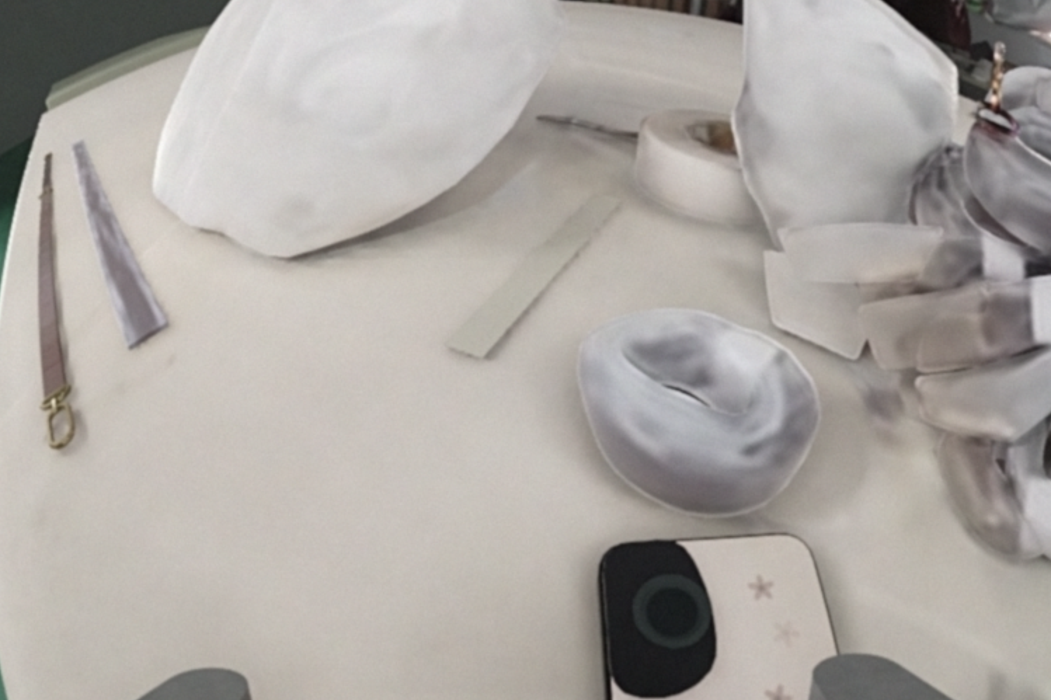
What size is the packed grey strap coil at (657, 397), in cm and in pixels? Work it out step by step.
Actual span ≈ 9.0 cm
Edge pixels: (576, 365), (805, 456)
Span in the image = √((805 − 576)² + (456 − 365)²) = 246 px
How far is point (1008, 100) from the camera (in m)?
0.217
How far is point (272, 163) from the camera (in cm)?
33.0
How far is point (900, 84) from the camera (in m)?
0.207
